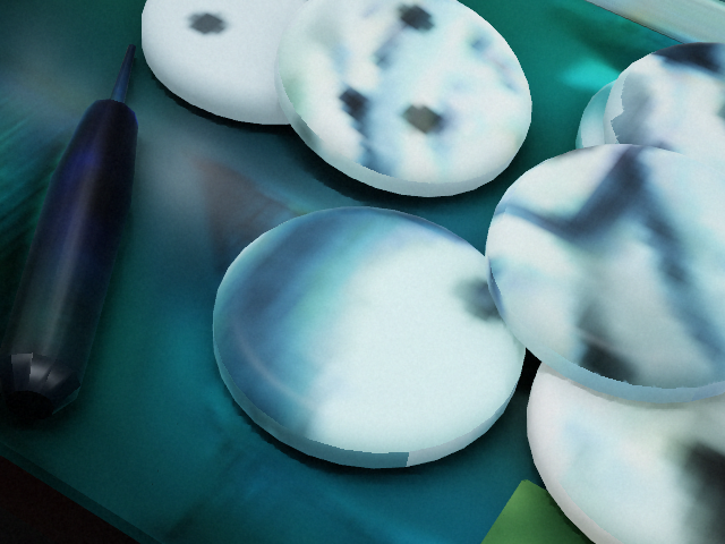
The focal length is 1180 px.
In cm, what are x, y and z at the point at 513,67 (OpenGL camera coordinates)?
(5.0, 6.8, -39.2)

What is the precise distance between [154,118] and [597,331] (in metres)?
0.165

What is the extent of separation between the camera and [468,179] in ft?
1.204

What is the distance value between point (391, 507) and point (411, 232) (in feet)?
0.271

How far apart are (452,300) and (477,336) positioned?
1.3 centimetres

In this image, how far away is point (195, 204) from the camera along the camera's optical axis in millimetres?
361

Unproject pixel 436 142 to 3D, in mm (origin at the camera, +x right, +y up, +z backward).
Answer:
(23, 40, -364)

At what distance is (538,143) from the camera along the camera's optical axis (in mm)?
398

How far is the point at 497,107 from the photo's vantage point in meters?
0.380

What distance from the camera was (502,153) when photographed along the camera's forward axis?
0.373 m

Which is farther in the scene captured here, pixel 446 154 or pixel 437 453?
pixel 446 154

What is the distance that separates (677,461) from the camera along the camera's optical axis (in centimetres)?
29.6

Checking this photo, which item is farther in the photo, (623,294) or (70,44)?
(70,44)

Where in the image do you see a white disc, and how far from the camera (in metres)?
[593, 298], 0.311 metres

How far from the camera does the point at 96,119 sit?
1.177ft

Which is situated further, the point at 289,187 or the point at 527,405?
the point at 289,187

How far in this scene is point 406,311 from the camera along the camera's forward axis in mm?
320

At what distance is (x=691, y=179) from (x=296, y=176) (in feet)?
0.395
